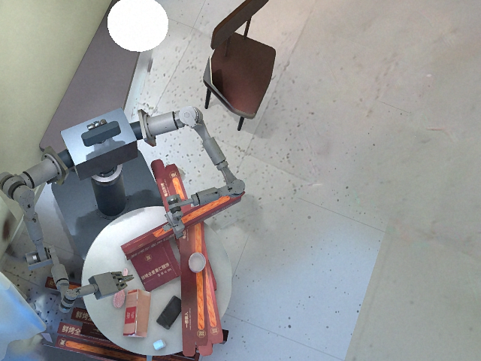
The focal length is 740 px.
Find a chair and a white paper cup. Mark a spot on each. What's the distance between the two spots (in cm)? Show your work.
Chair: at (233, 69), depth ~ 413.3 cm
White paper cup: at (198, 262), depth ~ 342.5 cm
Gap in the image plane ~ 101.4 cm
Depth gap = 413.3 - 342.5 = 70.8 cm
Distance = sqrt(gap in the image plane**2 + depth gap**2) = sqrt(101.4**2 + 70.8**2) = 123.7 cm
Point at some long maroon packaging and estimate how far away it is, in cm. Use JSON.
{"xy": [213, 310], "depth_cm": 337.1}
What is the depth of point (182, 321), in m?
3.337
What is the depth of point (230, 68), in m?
4.132
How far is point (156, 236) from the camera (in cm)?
334.6
